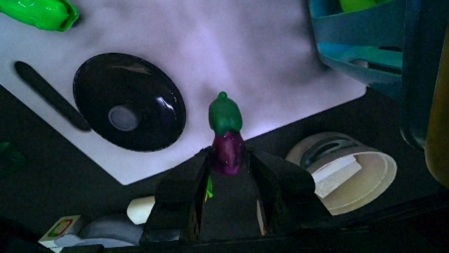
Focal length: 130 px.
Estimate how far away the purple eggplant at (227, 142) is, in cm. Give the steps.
Real size ≈ 7.6 cm
Endpoints: (225, 92), (229, 175)
Size in the image = √((229 - 225)² + (175 - 92)²) = 83 px
Distance from the camera = focal length × real size / size in the image = 130 × 7.6 / 83 = 11.9 cm
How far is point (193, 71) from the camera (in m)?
0.14
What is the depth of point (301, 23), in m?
0.12
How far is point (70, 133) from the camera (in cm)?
16.4
